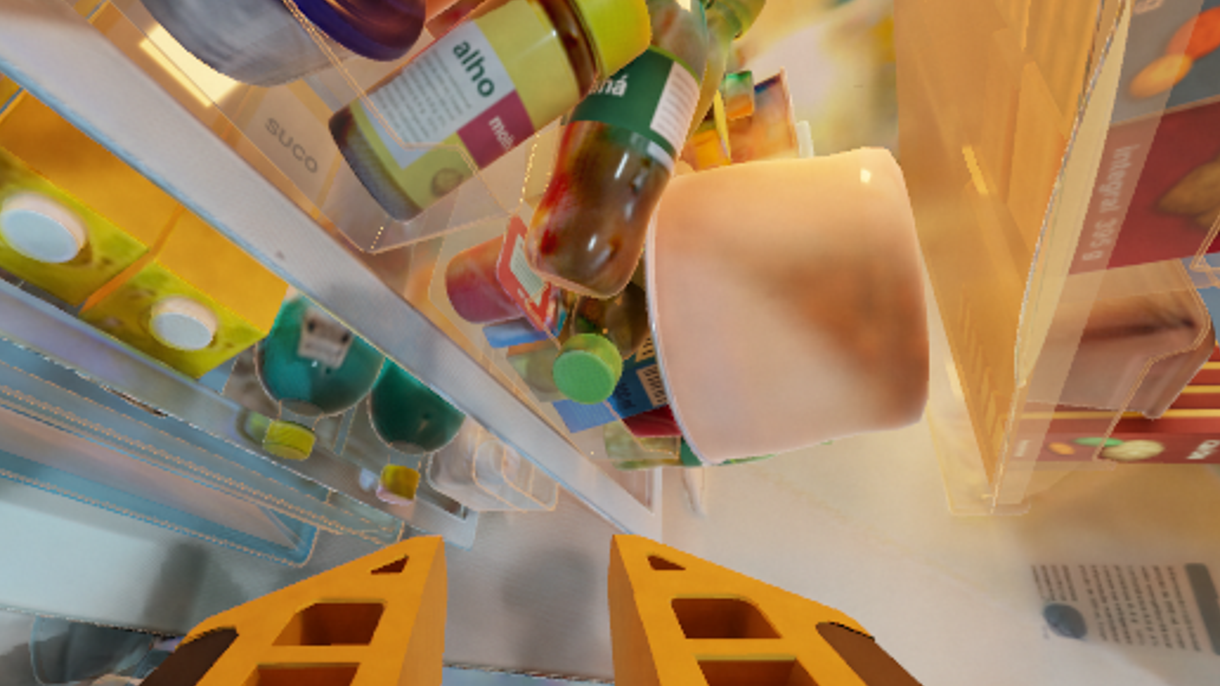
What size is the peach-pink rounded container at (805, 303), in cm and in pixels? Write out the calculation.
True size: about 13.6 cm
Edge pixels: (771, 161), (812, 446)
Size in pixels = sqrt((812 - 771)^2 + (446 - 161)^2) = 288 px
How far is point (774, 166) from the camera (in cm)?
26.7
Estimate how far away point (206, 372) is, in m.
0.370
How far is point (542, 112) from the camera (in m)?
0.213
